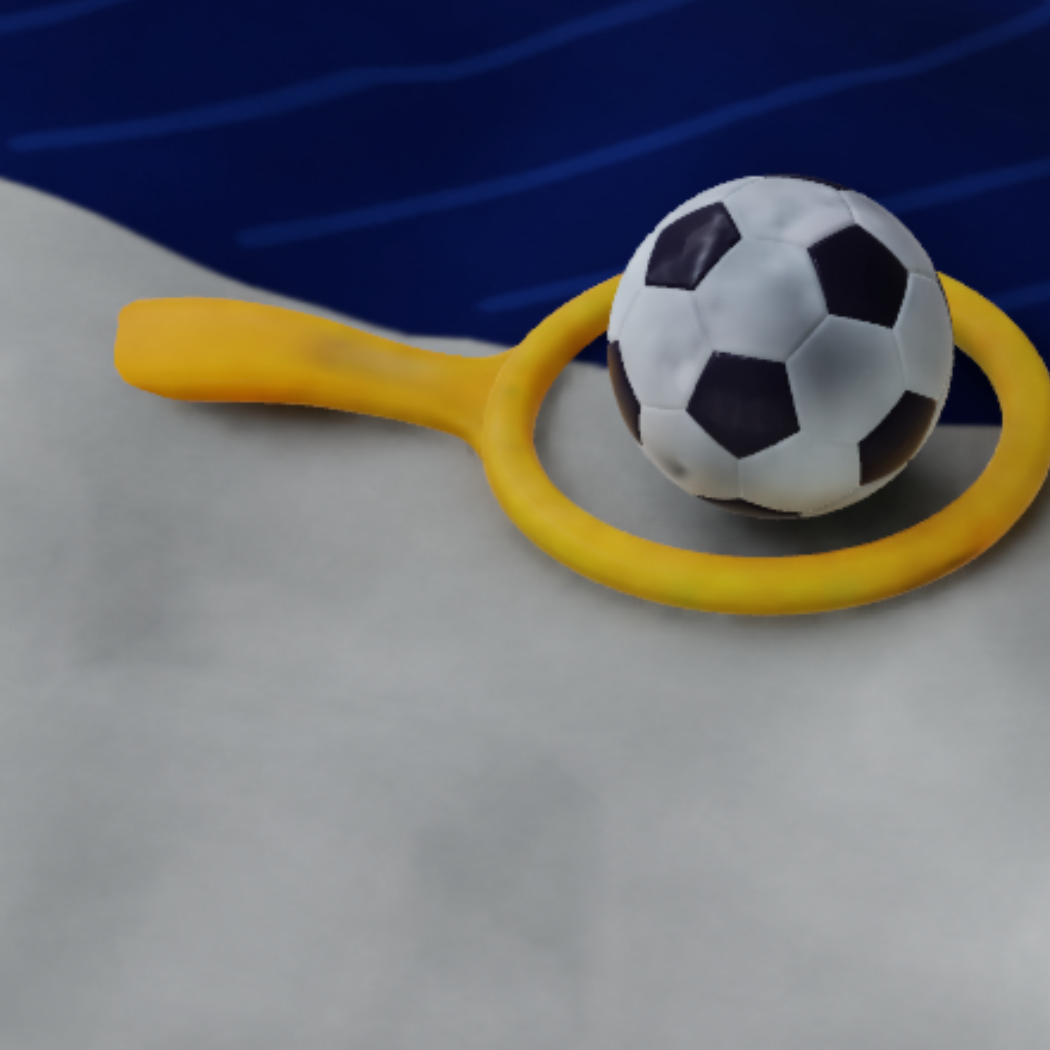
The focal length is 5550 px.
**Question:** The small soccer ball width (mm)?
**Answer:** around 36 mm

**Question:** Checking: how far is the small soccer ball from my camera right now (mm)?
**Answer:** around 564 mm

